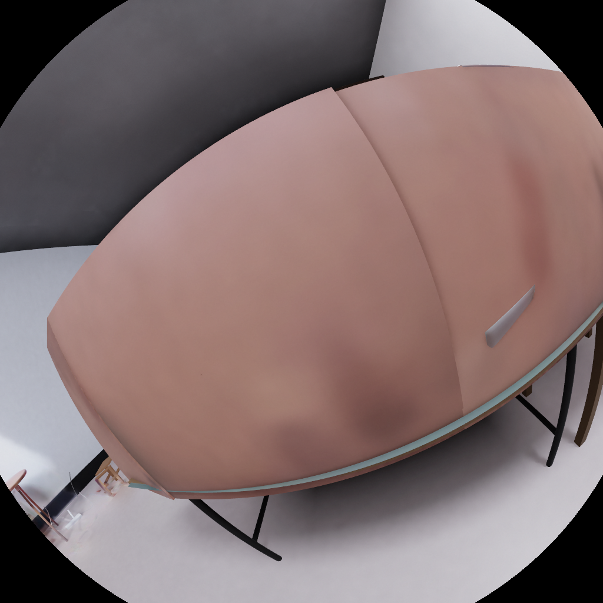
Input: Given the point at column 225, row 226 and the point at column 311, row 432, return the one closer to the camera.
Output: the point at column 225, row 226
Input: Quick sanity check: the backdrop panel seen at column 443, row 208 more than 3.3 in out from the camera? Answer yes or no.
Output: yes
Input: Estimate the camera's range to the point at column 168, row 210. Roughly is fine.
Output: 8 in
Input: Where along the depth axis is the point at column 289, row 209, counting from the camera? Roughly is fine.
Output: 8 in
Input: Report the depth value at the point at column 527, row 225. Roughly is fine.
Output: 7 in
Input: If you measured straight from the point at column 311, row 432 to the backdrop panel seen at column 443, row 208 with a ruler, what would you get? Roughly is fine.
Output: 11 in
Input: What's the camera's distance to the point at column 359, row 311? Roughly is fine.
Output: 9 in
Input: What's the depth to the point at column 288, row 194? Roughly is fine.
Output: 8 in
